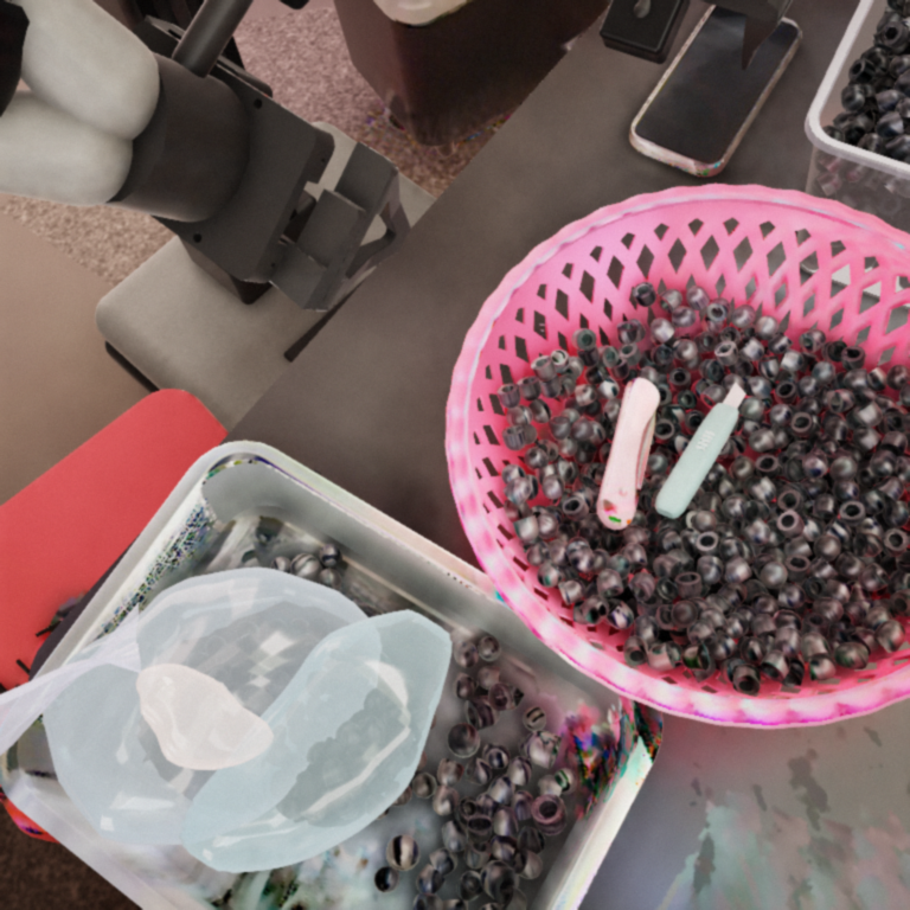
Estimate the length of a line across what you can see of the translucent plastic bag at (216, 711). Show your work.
True span ≈ 18.2 cm
Opposite edges: (60, 667), (416, 768)
Span in pixels = sqrt((416 - 60)^2 + (768 - 667)^2) = 370 px
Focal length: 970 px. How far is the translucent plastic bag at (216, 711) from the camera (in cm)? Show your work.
Distance = focal length * true span / span in pixels = 970 * 18.2 / 370 = 47.7 cm
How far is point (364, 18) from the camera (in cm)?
146.6
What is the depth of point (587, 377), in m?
0.603
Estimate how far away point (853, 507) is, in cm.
54.2
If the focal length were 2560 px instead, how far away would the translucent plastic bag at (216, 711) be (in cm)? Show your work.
Distance = focal length * true span / span in pixels = 2560 * 18.2 / 370 = 125.9 cm
